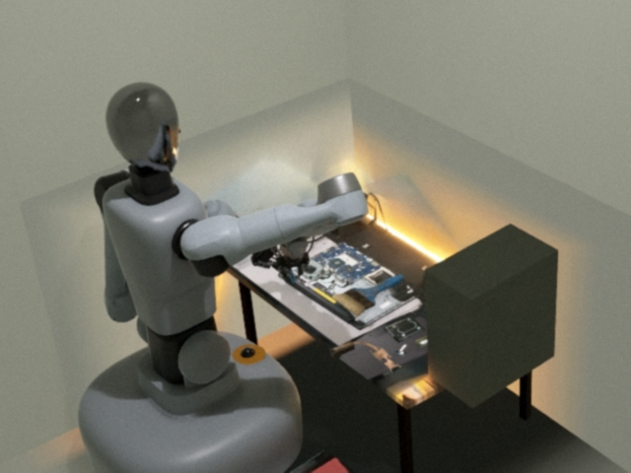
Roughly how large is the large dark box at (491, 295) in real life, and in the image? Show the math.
Real span ≈ 40.9 cm
Edges: (491, 233), (491, 395)
Span in pixels = 395 - 233 = 162 px
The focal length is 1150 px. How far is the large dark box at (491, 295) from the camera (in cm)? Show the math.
Depth = focal length · real span / span in pixels = 1150 · 40.9 / 162 = 290.3 cm
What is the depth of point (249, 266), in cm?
351.0
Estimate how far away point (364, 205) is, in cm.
265.4
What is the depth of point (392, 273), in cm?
339.2
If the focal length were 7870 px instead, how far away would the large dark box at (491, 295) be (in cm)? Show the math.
Depth = focal length · real span / span in pixels = 7870 · 40.9 / 162 = 1986.9 cm
